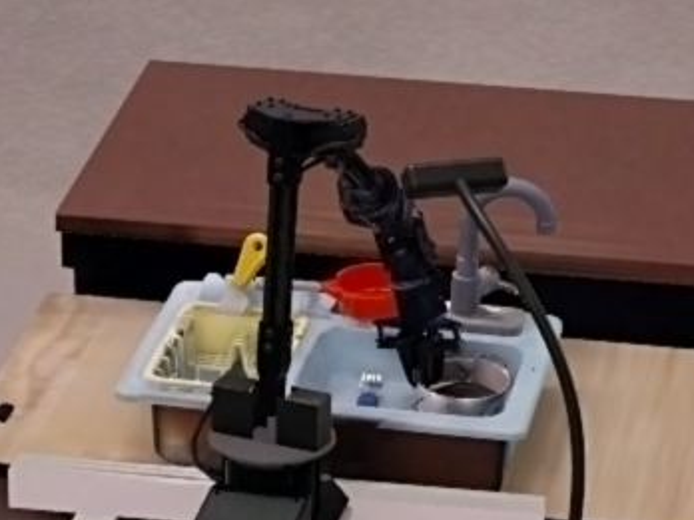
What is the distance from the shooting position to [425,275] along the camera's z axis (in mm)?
3374

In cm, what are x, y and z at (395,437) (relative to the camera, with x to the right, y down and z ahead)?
(4.7, 16.9, 329.0)

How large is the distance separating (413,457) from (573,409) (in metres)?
0.390

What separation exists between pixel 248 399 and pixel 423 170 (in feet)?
0.960

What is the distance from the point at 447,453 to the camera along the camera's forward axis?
10.784ft

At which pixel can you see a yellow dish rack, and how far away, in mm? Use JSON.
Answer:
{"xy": [210, 343], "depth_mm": 3472}

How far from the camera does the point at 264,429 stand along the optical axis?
3.180 metres

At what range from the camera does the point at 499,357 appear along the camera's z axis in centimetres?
342.9

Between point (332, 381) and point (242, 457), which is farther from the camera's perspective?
point (332, 381)

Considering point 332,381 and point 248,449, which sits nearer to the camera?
point 248,449

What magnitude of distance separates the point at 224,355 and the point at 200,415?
0.512 feet

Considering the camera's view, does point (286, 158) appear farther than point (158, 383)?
No

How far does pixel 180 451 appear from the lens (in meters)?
3.345

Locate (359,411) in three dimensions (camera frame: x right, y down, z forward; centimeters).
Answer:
(1.2, 14.4, 328.4)

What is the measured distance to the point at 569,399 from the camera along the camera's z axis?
293.3 cm

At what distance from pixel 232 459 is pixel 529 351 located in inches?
15.85

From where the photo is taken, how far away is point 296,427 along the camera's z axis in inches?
123.33

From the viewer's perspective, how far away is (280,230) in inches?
122.33

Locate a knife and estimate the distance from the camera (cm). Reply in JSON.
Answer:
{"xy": [240, 279], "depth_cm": 346.2}
